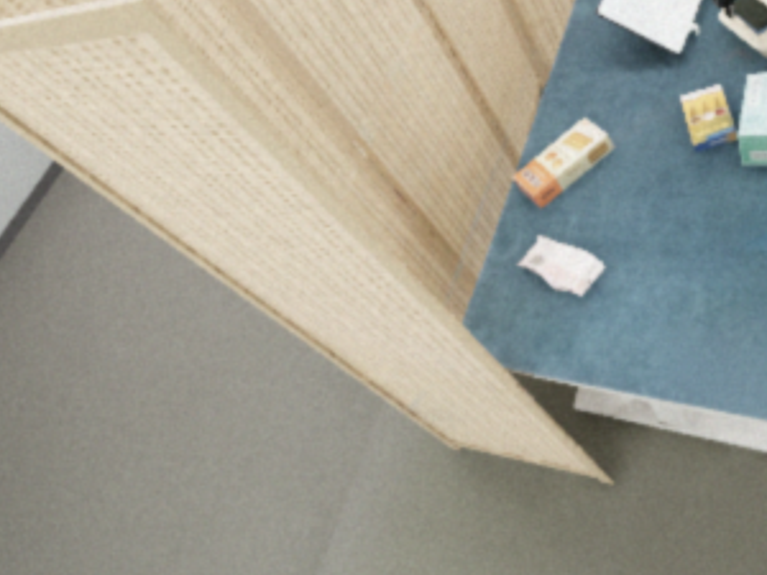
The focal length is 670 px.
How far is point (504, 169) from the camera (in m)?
2.386
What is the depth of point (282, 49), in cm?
149.6
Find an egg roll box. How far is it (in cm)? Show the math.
Pixel: (530, 177)
Opposite edges: (525, 193), (602, 130)
Size in pixels = √((602 − 525)² + (193 − 130)²) = 99 px
True size ≈ 22.7 cm
Depth = focal length × true size ÷ size in pixels = 670 × 22.7 ÷ 99 = 153.6 cm
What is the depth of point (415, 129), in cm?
192.6
